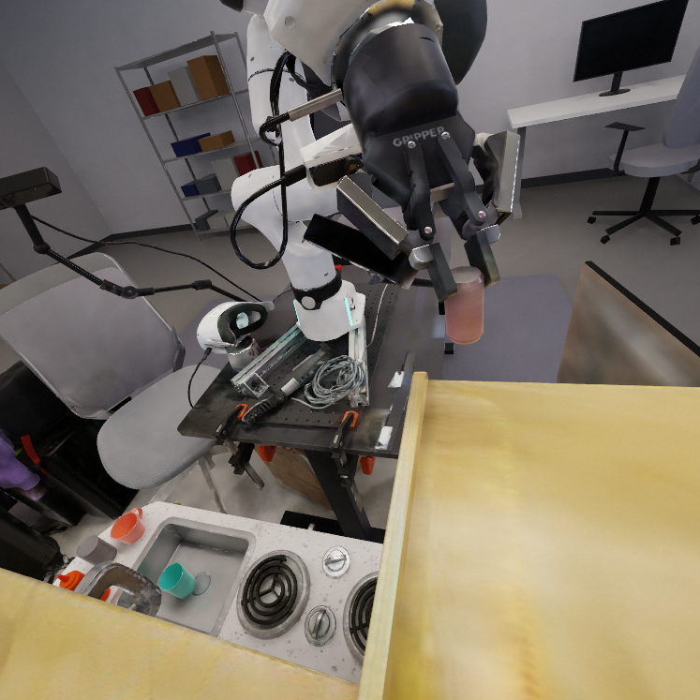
Say the depth of the coiled gray cable seen at column 315, row 380. Answer in centimeters. Use a full sentence.
Answer:
From the viewpoint of this photo, the coiled gray cable seen at column 315, row 380 is 76.6 cm away.
Does the surface at column 81, row 391 or the teal green cup seen at column 180, row 584 sit farther from the camera? Use a full sentence.
Answer:
Depth comparison of the surface at column 81, row 391 and the teal green cup seen at column 180, row 584: the farther is the surface at column 81, row 391.
Need to know if the headset seen at column 244, row 321 is further from the camera than the surface at column 634, row 530. Yes or no?
Answer:
Yes
